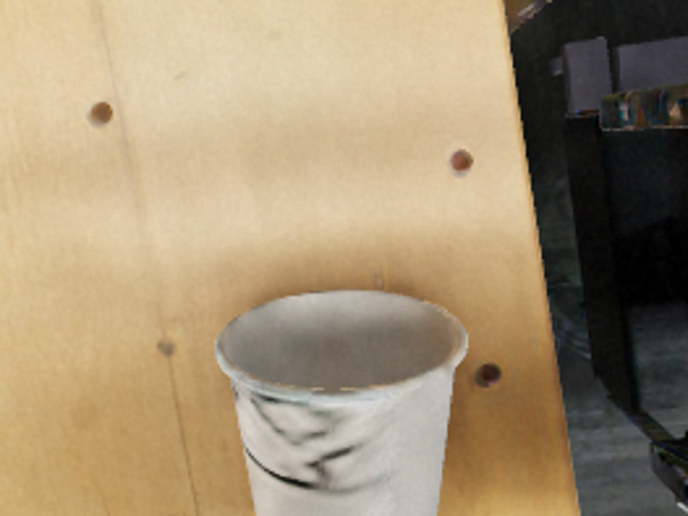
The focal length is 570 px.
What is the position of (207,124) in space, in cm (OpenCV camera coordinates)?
(-5.0, -5.0, 20.1)

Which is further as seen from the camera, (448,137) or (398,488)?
(448,137)

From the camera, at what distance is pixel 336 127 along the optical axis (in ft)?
0.66

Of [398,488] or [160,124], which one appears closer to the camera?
[398,488]

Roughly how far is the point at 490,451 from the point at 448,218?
90mm

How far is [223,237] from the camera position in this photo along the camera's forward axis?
0.21m

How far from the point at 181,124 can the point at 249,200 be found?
3.7 cm

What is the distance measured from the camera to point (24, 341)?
0.22m

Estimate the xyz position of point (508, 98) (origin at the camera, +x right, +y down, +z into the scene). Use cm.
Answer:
(5.9, -6.0, 20.0)

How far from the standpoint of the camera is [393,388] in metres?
0.15

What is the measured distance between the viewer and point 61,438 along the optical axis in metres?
0.23

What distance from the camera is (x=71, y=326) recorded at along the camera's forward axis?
8.49 inches

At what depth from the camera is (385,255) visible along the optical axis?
0.693ft

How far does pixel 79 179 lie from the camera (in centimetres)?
20.4

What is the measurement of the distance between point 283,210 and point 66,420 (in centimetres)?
11.5

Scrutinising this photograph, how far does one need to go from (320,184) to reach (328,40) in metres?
0.05
